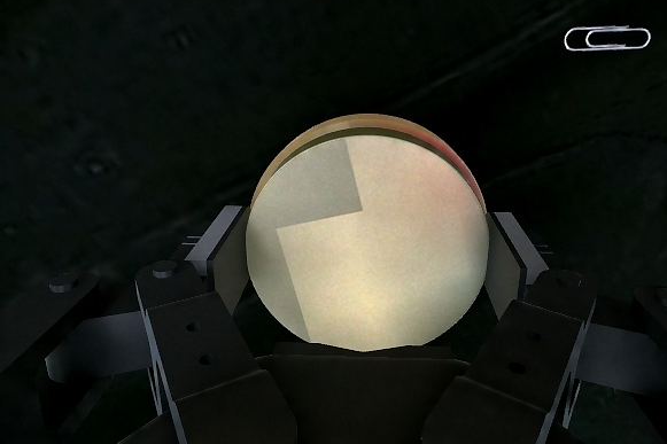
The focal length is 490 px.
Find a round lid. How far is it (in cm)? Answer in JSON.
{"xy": [395, 224], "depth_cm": 14.1}
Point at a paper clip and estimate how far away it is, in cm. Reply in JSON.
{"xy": [621, 45], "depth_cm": 16.2}
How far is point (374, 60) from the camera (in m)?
0.165
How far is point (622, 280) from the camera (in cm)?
19.0
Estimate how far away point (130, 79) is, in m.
0.168
